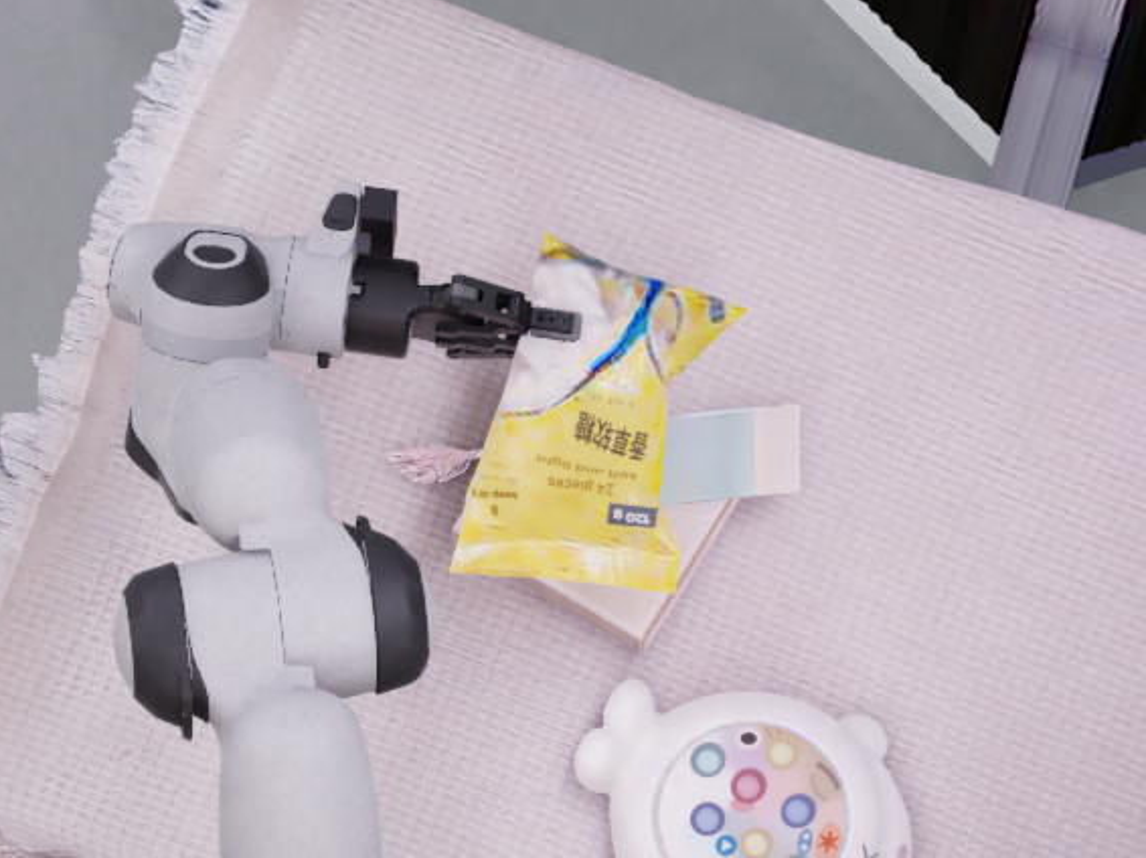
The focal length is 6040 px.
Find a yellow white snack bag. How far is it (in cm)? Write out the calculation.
Position in the image: (598, 440)
Edge pixels: (561, 580), (638, 275)
Span in the image = √((638 − 561)² + (580 − 275)²) = 315 px
Actual span ≈ 23.8 cm
Depth = focal length × actual span ÷ span in the image = 6040 × 23.8 ÷ 315 = 456.4 cm
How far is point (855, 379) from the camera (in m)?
4.663
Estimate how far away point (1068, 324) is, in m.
4.671
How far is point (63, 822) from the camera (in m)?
4.577
